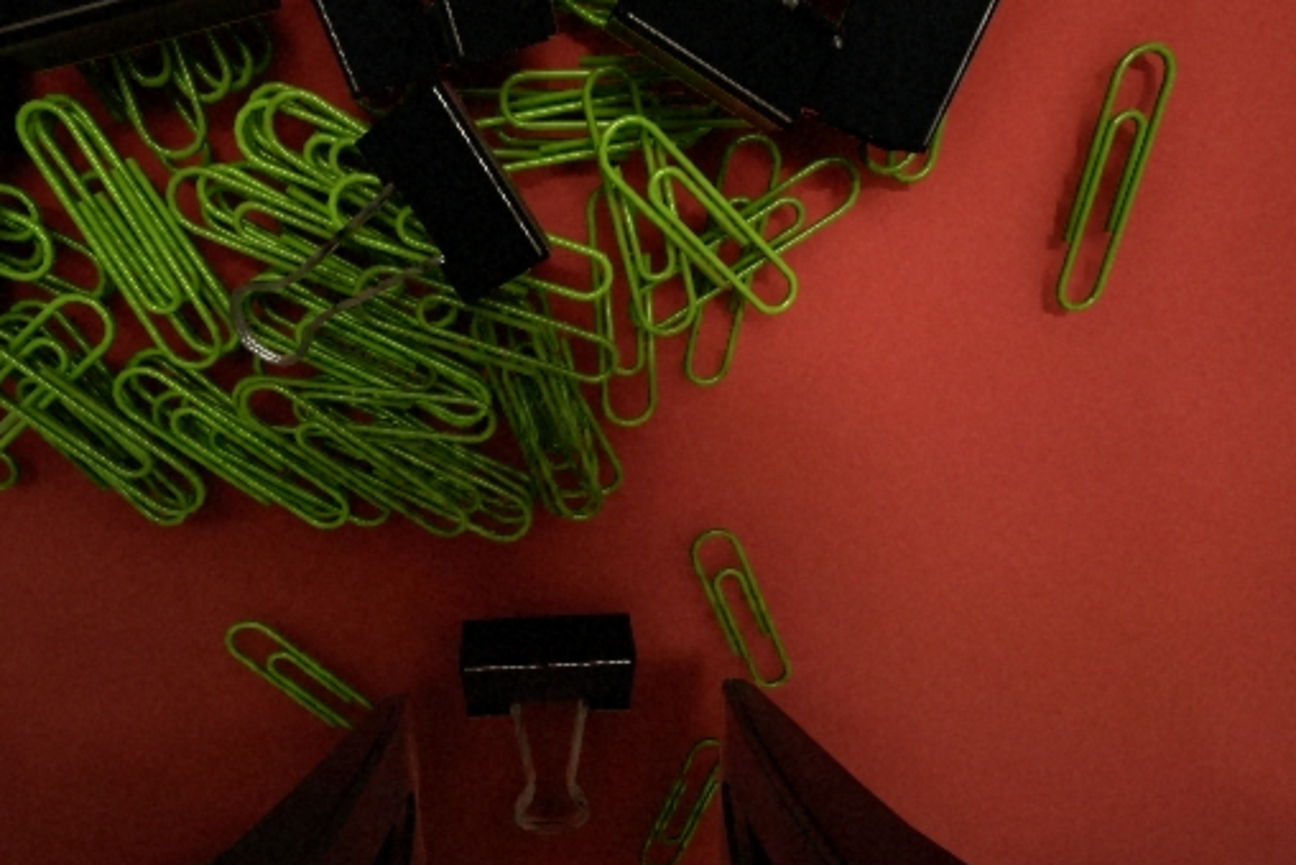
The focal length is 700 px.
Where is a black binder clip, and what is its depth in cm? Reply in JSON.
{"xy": [493, 654], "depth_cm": 9.8}
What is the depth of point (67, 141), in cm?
7.9
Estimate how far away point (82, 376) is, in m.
0.08
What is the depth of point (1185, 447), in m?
0.10
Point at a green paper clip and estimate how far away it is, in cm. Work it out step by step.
Position in the image: (266, 493)
Edge pixels: (117, 376), (344, 522)
Span in pixels = sqrt((344 - 117)^2 + (522 - 376)^2) = 270 px
True span: about 3.1 cm
Depth = focal length * true span / span in pixels = 700 * 3.1 / 270 = 8.0 cm
